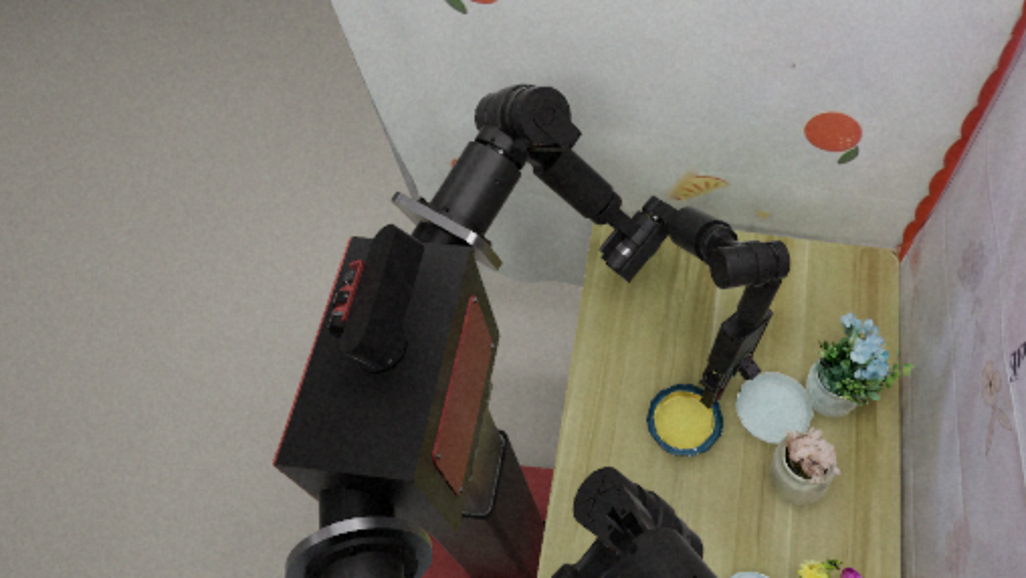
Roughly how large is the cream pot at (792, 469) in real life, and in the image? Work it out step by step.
Actual span ≈ 10.5 cm
Opposite edges: (777, 446), (828, 485)
Span in pixels = sqrt((828 - 777)^2 + (485 - 446)^2) = 64 px
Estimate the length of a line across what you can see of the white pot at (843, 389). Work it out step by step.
Actual span ≈ 16.4 cm
Opposite edges: (806, 389), (884, 343)
Span in pixels = sqrt((884 - 806)^2 + (389 - 343)^2) = 91 px
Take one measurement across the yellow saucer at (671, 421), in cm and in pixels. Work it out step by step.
Actual span ≈ 10.9 cm
Opposite edges: (654, 420), (714, 420)
Span in pixels = 714 - 654 = 60 px
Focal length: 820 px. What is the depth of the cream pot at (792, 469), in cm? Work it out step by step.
Distance = focal length * actual span / span in pixels = 820 * 10.5 / 64 = 134.5 cm
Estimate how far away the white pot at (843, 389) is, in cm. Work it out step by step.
Distance = focal length * actual span / span in pixels = 820 * 16.4 / 91 = 147.8 cm
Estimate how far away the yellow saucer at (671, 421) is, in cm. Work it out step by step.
Distance = focal length * actual span / span in pixels = 820 * 10.9 / 60 = 149.0 cm
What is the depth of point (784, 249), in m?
1.188
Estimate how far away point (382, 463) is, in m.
0.940
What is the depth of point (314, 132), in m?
2.884
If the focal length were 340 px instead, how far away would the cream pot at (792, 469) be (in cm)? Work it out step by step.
Distance = focal length * actual span / span in pixels = 340 * 10.5 / 64 = 55.8 cm
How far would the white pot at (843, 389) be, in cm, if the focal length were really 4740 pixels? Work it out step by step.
Distance = focal length * actual span / span in pixels = 4740 * 16.4 / 91 = 854.2 cm
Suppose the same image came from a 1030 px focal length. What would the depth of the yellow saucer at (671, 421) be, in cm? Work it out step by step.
Distance = focal length * actual span / span in pixels = 1030 * 10.9 / 60 = 187.1 cm
